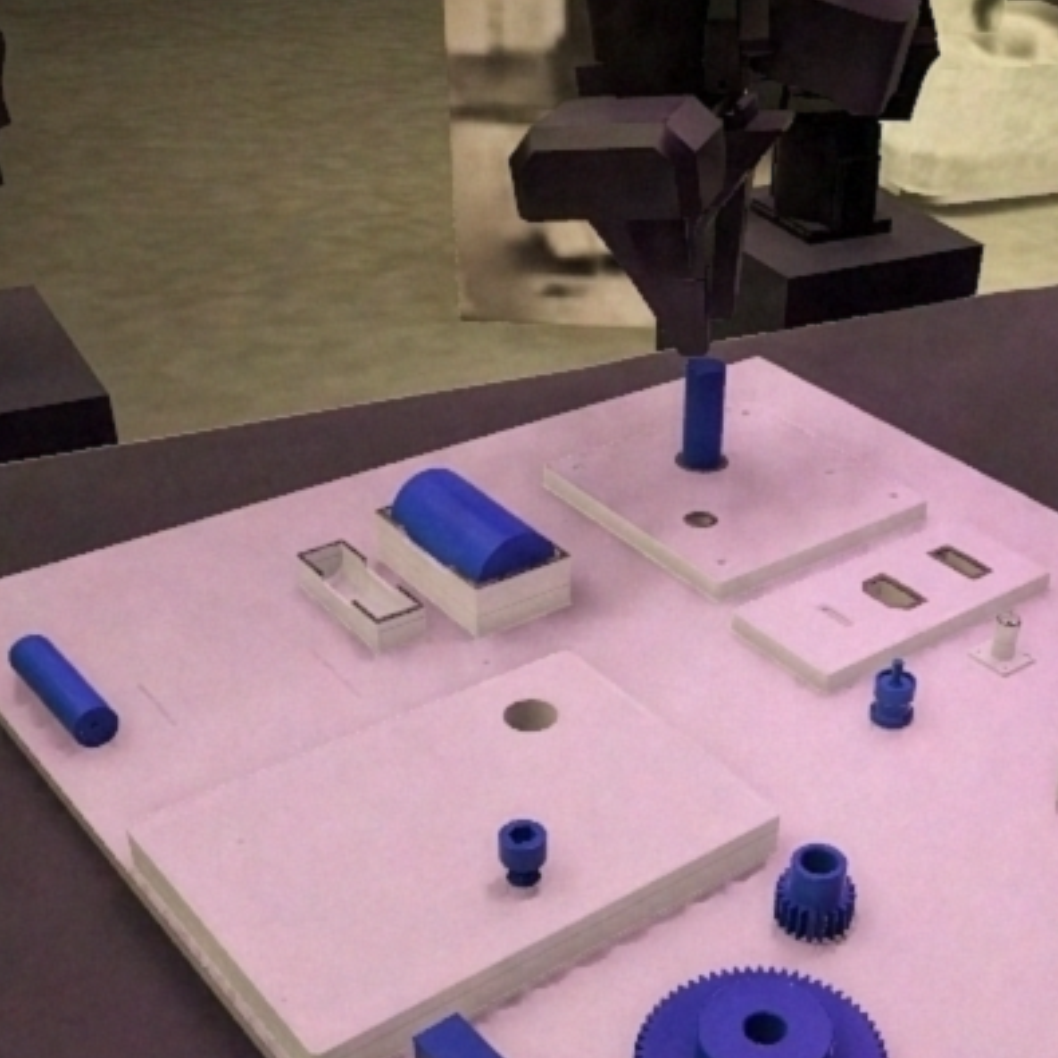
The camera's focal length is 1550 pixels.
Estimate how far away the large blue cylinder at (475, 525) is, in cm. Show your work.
True span ~ 2.9 cm
Edge pixels: (445, 567), (493, 501)
Apparent span = sqrt((493 - 445)**2 + (567 - 501)**2) = 82 px
Depth = focal length * true span / apparent span = 1550 * 2.9 / 82 = 54.8 cm
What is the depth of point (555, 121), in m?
0.484
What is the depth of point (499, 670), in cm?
51.8
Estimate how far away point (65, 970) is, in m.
0.407
